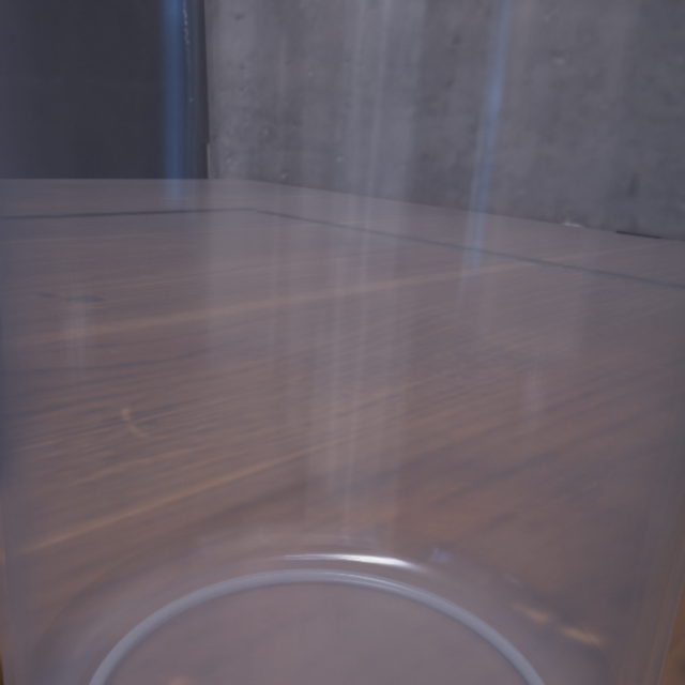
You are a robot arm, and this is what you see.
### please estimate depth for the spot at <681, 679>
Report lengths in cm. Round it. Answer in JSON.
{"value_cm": 10}

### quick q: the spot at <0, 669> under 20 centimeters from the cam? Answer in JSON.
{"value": true}

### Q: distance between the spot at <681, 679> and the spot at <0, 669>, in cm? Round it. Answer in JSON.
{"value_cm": 9}

